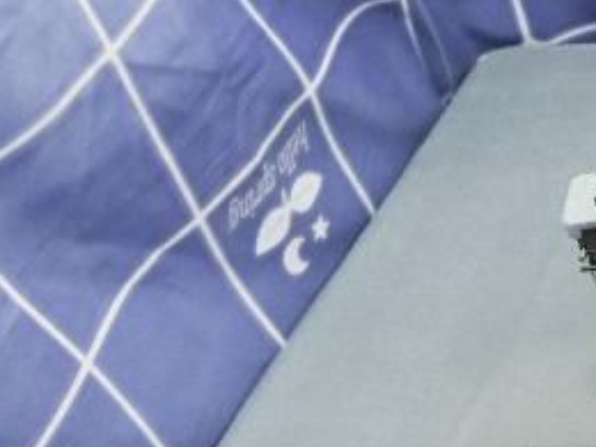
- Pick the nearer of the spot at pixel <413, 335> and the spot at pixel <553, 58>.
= spot at pixel <413, 335>
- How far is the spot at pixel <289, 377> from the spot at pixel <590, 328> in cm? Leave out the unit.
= 24.3
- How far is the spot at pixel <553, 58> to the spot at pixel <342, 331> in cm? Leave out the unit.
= 36.9
